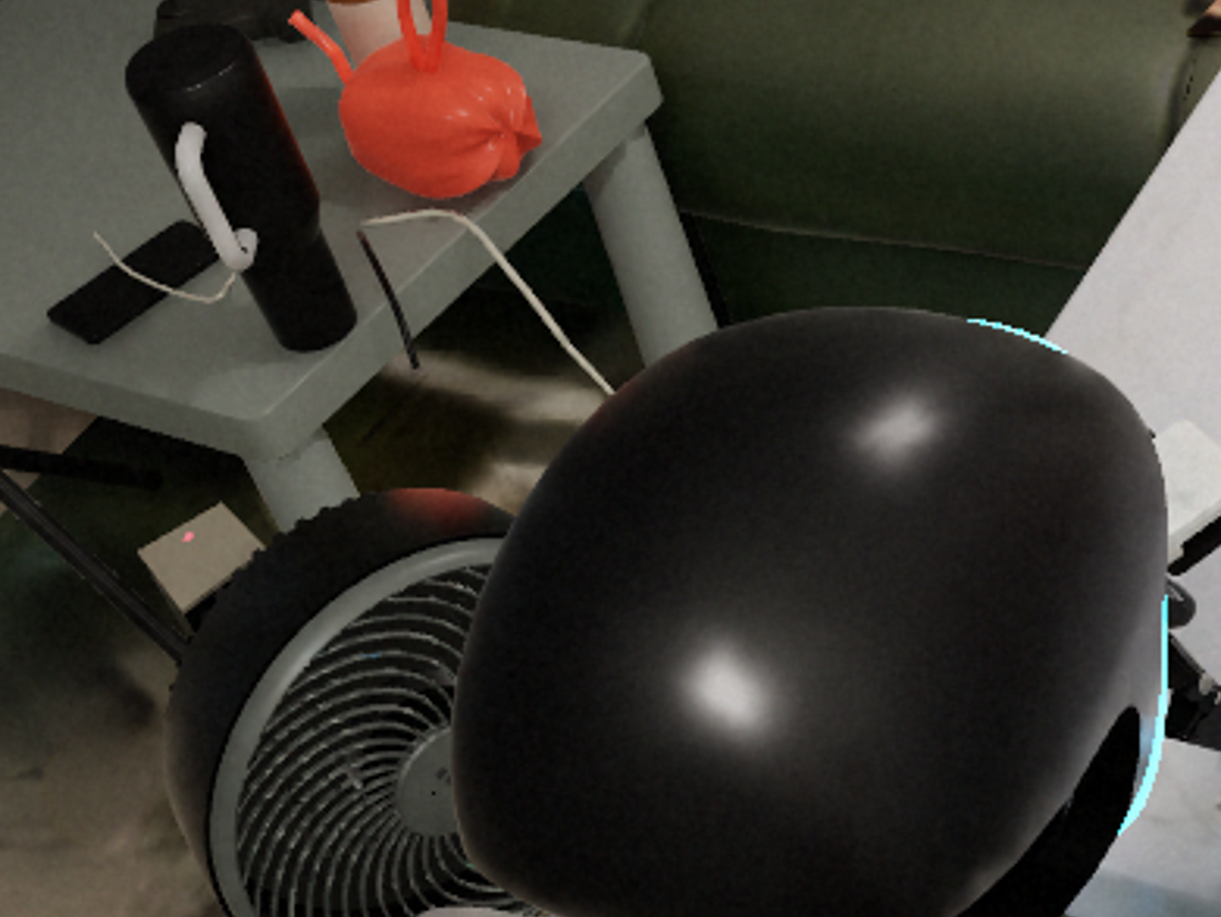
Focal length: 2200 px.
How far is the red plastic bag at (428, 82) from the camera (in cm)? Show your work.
Real size: about 13.7 cm
Endpoints: (341, 124), (486, 56)
Apparent size = sqrt((486 - 341)^2 + (124 - 56)^2) = 160 px
Depth = focal length * real size / apparent size = 2200 * 13.7 / 160 = 188.4 cm
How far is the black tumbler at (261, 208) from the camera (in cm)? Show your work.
Real size: about 26.8 cm
Endpoints: (172, 31), (330, 346)
Apparent size = sqrt((330 - 172)^2 + (346 - 31)^2) = 352 px
Depth = focal length * real size / apparent size = 2200 * 26.8 / 352 = 167.5 cm
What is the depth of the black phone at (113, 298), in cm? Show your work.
Real size: about 7.8 cm
Endpoints: (66, 331), (140, 280)
Apparent size = sqrt((140 - 66)^2 + (331 - 280)^2) = 90 px
Depth = focal length * real size / apparent size = 2200 * 7.8 / 90 = 190.7 cm
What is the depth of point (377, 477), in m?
2.429
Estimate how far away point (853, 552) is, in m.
0.339
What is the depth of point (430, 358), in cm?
255.2
